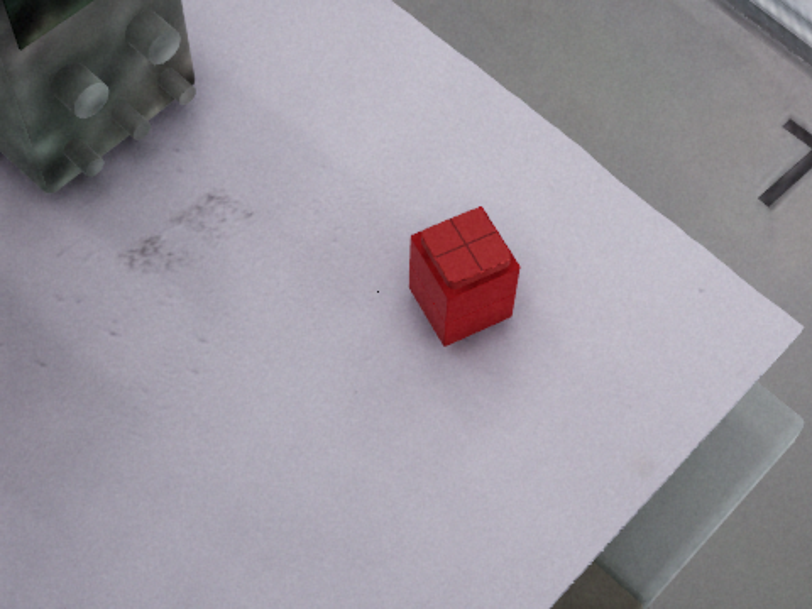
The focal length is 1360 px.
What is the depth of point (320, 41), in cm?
60.7
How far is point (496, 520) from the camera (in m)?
0.503
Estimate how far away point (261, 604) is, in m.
0.479
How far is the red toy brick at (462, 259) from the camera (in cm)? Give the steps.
Physical span ≈ 3.6 cm
Opposite edges: (445, 220), (483, 305)
Span in pixels = √((483 - 445)² + (305 - 220)²) = 93 px
Distance from the camera = focal length × physical span / span in pixels = 1360 × 3.6 / 93 = 52.6 cm
